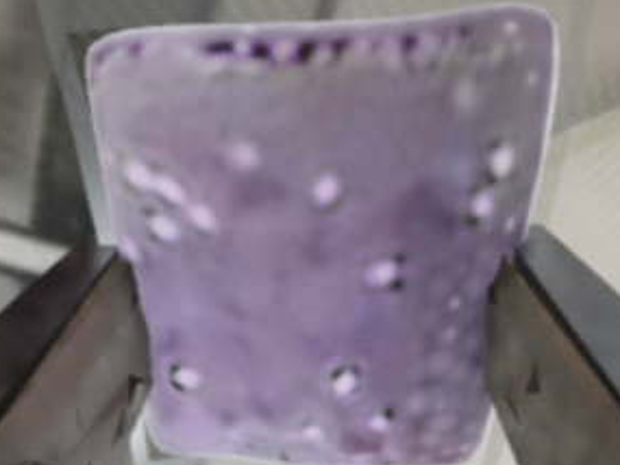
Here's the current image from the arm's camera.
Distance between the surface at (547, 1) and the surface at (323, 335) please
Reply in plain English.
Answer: Measured in 3D, the distance from the surface at (547, 1) to the surface at (323, 335) is 0.067 meters.
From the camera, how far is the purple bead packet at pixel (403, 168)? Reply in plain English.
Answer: From the viewpoint of this photo, the purple bead packet at pixel (403, 168) is 0.058 meters away.
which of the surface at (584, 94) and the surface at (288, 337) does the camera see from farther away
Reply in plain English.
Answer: Of the two, the surface at (584, 94) and the surface at (288, 337), the farther is the surface at (584, 94).
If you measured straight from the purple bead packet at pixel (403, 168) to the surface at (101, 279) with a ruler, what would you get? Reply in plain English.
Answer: The Euclidean distance from the purple bead packet at pixel (403, 168) to the surface at (101, 279) measures 0.029 meters.
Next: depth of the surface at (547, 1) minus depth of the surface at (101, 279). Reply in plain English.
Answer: Behind the surface at (101, 279), at a greater camera distance, sits the surface at (547, 1), by 0.039 meters.
